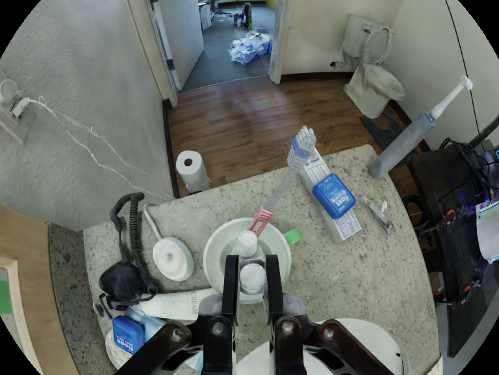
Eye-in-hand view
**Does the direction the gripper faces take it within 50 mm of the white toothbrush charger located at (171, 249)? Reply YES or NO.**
NO.

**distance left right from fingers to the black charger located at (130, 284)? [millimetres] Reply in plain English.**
151 mm left.

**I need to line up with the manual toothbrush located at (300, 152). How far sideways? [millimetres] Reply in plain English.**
For the manual toothbrush located at (300, 152): 29 mm right.

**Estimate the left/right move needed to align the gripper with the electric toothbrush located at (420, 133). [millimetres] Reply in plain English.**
About 214 mm right, I think.

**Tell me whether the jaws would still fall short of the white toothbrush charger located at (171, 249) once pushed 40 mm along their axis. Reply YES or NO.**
YES.

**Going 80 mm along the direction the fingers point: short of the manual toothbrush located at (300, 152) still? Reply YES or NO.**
NO.

